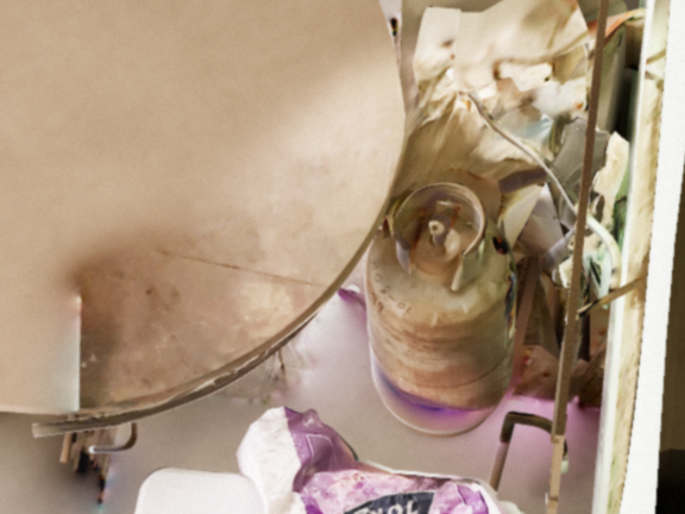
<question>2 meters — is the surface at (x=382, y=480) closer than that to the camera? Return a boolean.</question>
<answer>false</answer>
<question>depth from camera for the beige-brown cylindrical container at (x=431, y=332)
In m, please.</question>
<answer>4.21</answer>
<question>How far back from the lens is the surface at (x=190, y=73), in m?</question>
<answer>4.25</answer>
